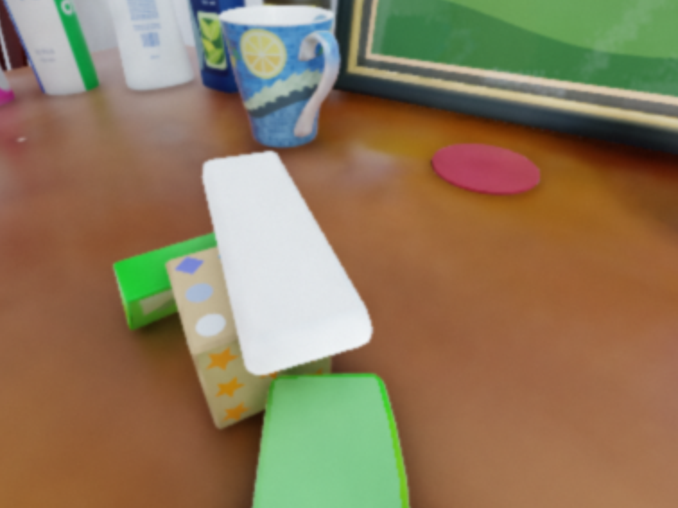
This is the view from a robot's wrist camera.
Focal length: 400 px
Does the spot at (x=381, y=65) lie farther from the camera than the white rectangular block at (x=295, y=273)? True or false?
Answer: True
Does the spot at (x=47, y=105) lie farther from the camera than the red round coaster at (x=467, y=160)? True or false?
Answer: True
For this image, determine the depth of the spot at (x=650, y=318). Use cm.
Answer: Maybe 21.8 cm.
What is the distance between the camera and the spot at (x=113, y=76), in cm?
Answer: Roughly 53.8 cm.
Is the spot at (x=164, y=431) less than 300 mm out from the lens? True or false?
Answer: True
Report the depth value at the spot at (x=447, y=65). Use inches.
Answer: Somewhere near 16.8 in.
